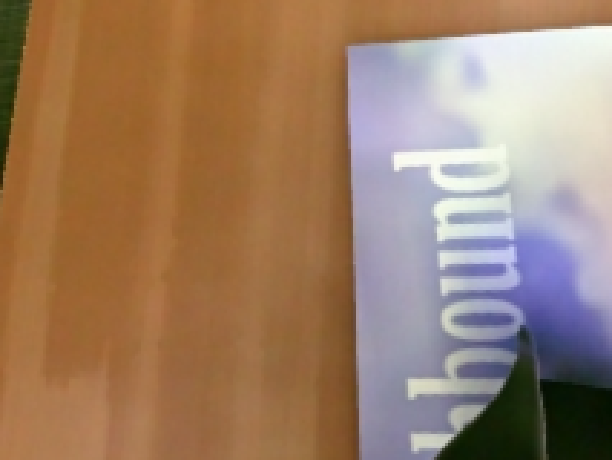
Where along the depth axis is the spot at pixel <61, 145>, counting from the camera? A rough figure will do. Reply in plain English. The camera sees the spot at pixel <61, 145> at a depth of 21 cm.
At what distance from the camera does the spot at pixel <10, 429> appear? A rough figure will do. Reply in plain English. The spot at pixel <10, 429> has a depth from the camera of 22 cm.
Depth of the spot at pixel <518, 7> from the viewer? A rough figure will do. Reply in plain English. Relative to the camera, the spot at pixel <518, 7> sits at a depth of 15 cm.
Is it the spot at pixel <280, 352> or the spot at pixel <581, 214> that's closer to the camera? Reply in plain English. Checking the spot at pixel <280, 352> against the spot at pixel <581, 214>, the one with less depth is the spot at pixel <581, 214>.
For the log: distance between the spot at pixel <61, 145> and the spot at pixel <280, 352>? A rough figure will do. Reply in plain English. The spot at pixel <280, 352> lies at a distance from the spot at pixel <61, 145> of about 11 cm.
